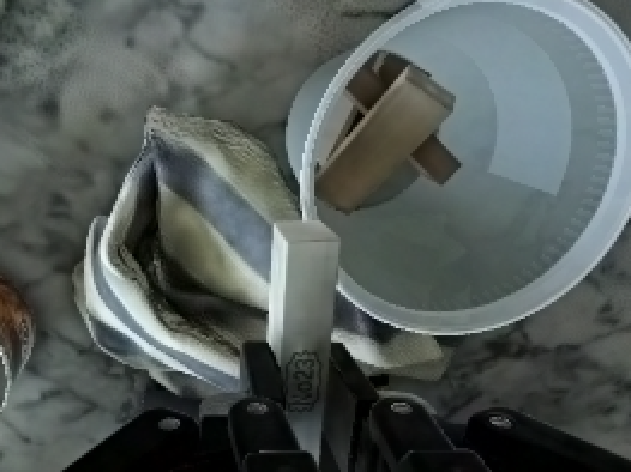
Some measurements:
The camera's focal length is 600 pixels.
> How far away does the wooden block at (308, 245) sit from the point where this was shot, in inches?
6 in
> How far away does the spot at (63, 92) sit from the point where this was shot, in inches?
12 in
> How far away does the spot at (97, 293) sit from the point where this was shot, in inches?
11 in
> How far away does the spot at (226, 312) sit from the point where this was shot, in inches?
11 in
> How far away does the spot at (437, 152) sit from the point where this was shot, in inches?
12 in
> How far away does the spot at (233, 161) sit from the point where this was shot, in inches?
11 in
